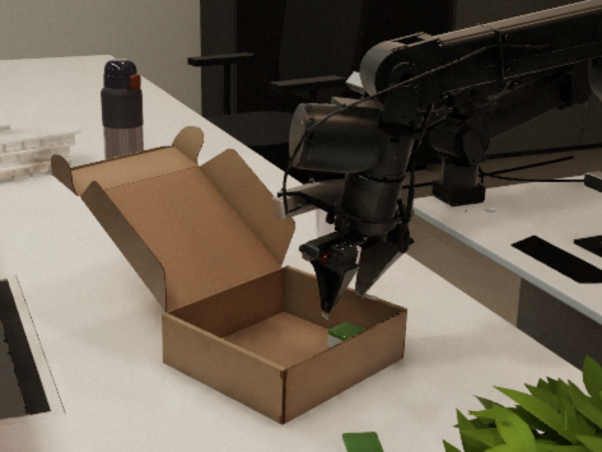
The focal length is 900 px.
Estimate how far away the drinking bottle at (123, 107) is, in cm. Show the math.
Physical size ≈ 7.4 cm
Opposite edges: (102, 109), (142, 107)
Size in the image = √((142 - 102)² + (109 - 107)²) = 40 px
Depth = focal length × physical size / size in the image = 900 × 7.4 / 40 = 166.5 cm
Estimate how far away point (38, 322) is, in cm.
111.2
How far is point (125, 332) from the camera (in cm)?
108.7
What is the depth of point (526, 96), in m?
1.565
